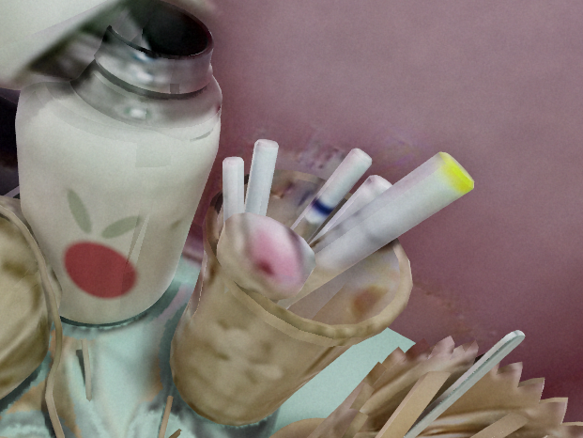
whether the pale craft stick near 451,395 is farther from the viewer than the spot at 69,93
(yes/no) Yes
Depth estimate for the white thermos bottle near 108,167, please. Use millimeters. The depth of the white thermos bottle near 108,167 is 130 millimeters.
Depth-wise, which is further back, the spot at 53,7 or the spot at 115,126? Of the spot at 53,7 and the spot at 115,126, the one farther from the camera is the spot at 115,126.
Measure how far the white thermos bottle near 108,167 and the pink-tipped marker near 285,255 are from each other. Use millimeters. The vector from the white thermos bottle near 108,167 to the pink-tipped marker near 285,255 has a length of 67 millimeters.
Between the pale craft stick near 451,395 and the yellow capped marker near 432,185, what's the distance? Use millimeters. As the crow flies, the pale craft stick near 451,395 to the yellow capped marker near 432,185 is 75 millimeters.
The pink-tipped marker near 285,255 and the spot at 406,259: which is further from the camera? Given the pink-tipped marker near 285,255 and the spot at 406,259, the farther one from the lens is the spot at 406,259.
